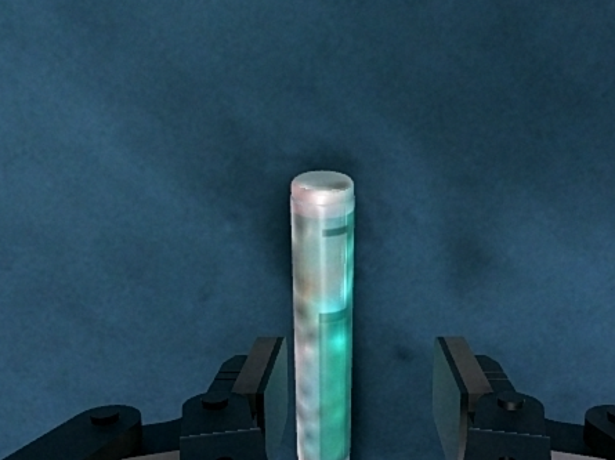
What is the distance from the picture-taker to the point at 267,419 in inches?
5.28

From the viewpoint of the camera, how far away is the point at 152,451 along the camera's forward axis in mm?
117

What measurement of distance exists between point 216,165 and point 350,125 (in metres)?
0.04

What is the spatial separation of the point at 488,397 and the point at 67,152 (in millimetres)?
127

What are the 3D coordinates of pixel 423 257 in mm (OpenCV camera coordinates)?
(34, 8, 193)

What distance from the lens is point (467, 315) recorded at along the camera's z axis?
0.657ft

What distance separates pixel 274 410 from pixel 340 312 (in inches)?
1.78

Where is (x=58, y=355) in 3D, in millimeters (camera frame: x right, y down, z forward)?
(-77, 39, 211)

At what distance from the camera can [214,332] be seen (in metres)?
0.21

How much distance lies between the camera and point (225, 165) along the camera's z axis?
0.607 ft

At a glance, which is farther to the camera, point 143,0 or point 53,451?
point 143,0

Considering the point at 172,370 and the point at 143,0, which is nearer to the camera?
the point at 143,0

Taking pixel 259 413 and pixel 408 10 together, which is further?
pixel 408 10

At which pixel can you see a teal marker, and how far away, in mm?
(332, 410), 195 mm

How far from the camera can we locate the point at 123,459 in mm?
114

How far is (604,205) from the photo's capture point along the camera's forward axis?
7.28 inches

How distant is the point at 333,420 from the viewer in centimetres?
19.7

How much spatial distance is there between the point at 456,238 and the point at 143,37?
0.10 meters
